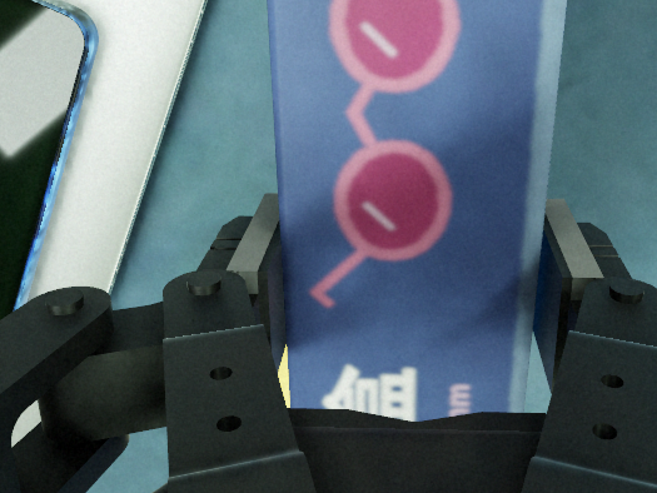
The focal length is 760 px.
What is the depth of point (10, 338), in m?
0.100
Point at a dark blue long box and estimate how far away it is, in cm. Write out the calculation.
Position in the image: (441, 104)
Endpoints: (274, 124), (554, 119)
Size in pixels = √((554 - 274)² + (124 - 119)²) = 280 px
Actual size ≈ 4.5 cm
Depth = focal length · actual size / size in pixels = 760 · 4.5 / 280 = 12.2 cm
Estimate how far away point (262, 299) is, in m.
0.122
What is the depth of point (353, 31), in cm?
11.8
